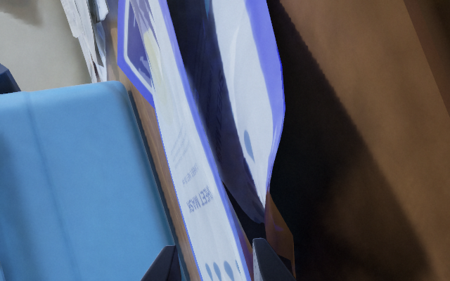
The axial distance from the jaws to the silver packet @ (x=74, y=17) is 13.7 inches.
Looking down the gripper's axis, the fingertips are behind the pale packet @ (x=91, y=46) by 11.7 inches.
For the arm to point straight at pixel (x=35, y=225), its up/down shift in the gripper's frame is 4.6 inches down.
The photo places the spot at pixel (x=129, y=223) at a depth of 12.6 inches.
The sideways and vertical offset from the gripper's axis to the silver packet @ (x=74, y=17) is 5.1 inches left and 1.0 inches down.
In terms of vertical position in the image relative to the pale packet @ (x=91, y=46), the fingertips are further down.
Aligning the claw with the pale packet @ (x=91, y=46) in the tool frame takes 4.1 inches left and 1.5 inches down.
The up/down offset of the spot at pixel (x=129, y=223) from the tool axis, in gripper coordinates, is 5.2 inches down.
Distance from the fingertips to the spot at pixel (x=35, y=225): 8.9 inches.
